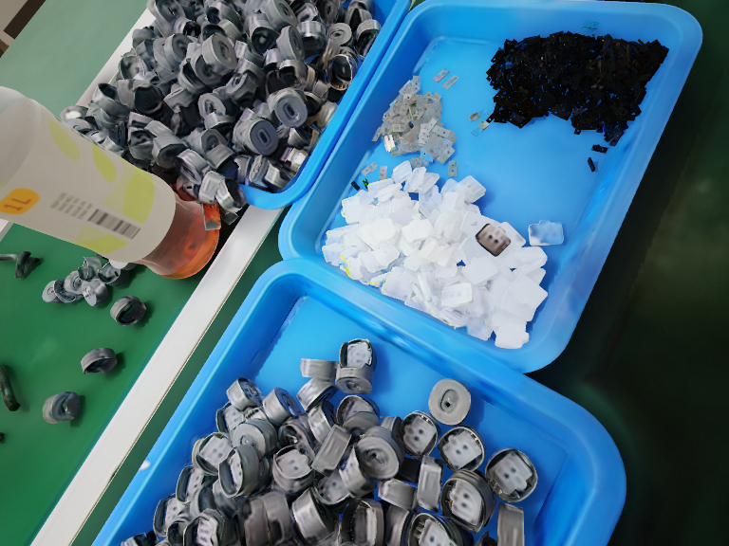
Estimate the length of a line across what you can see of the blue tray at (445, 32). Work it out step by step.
True span ≈ 22.5 cm
Edges: (371, 80), (630, 204)
Apparent span = √((630 - 371)² + (204 - 80)²) = 287 px
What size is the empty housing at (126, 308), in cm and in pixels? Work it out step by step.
True span ≈ 2.9 cm
Edges: (118, 300), (138, 320)
Apparent span = √((138 - 118)² + (320 - 300)²) = 28 px
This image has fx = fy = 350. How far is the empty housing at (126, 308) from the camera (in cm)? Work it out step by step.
Depth = focal length × true span / apparent span = 350 × 2.9 / 28 = 36.2 cm
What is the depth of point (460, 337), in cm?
21.9
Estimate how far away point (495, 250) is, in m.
0.239
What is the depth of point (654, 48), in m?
0.247
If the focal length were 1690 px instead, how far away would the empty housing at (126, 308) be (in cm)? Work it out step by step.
Depth = focal length × true span / apparent span = 1690 × 2.9 / 28 = 175.0 cm
